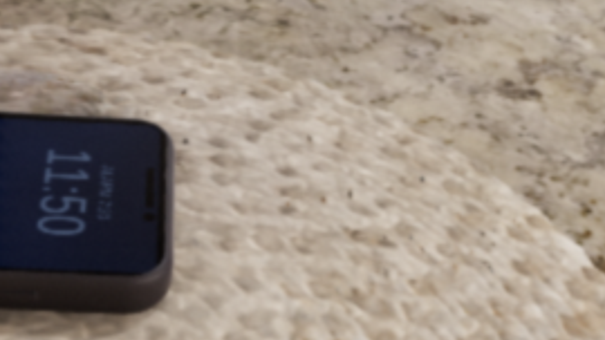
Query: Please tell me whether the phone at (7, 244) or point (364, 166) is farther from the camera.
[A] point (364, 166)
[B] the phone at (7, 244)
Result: A
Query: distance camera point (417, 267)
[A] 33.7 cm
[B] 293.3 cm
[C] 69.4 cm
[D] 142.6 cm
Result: A
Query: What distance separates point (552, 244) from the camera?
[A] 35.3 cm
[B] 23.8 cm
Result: A
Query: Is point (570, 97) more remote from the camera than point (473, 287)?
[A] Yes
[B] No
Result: A
